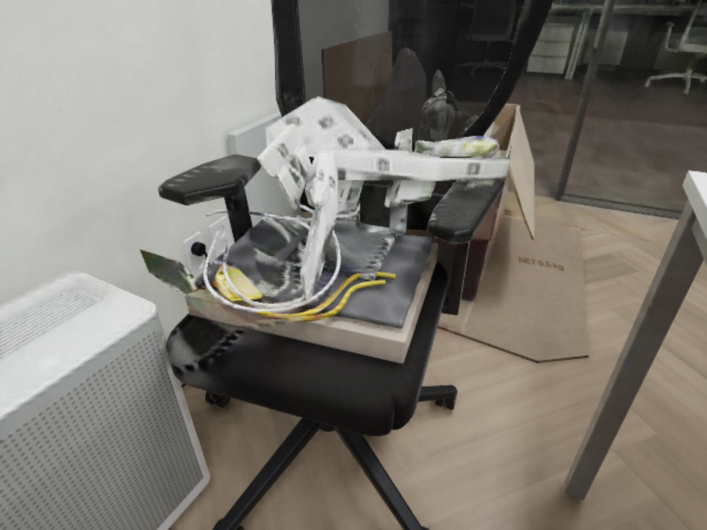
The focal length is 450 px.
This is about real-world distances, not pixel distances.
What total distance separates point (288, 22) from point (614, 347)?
1.283 meters

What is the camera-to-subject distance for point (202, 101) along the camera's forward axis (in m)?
1.195

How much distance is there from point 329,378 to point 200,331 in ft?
0.813

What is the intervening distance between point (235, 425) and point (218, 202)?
25.13 inches

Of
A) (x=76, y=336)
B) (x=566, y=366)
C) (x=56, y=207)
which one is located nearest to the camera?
(x=76, y=336)

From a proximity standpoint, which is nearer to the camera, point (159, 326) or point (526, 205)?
point (159, 326)

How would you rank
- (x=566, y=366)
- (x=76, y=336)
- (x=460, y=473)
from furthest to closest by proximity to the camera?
(x=566, y=366) → (x=460, y=473) → (x=76, y=336)

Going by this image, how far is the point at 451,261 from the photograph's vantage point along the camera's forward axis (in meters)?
1.498

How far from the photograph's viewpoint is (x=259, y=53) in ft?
4.461

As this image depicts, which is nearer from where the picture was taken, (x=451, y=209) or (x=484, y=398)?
(x=451, y=209)

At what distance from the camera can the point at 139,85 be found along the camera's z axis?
1012mm

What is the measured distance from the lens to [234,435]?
3.705 feet

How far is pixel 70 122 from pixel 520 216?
1807 mm

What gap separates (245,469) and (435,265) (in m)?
0.652

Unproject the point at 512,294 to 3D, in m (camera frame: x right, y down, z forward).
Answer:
(0.564, 0.104, 1.592)

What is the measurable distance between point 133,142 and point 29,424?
2.153 ft

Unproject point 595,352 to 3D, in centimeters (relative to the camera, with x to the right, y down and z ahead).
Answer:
(73.6, 26.7, 135.8)

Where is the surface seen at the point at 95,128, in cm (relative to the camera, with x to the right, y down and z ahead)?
(-54.2, -28.6, 93.9)

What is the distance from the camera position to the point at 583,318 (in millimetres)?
1476

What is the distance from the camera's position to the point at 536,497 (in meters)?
0.987

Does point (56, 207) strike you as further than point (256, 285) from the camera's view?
Yes

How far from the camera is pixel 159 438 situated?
0.835m

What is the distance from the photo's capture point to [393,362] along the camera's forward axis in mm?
699
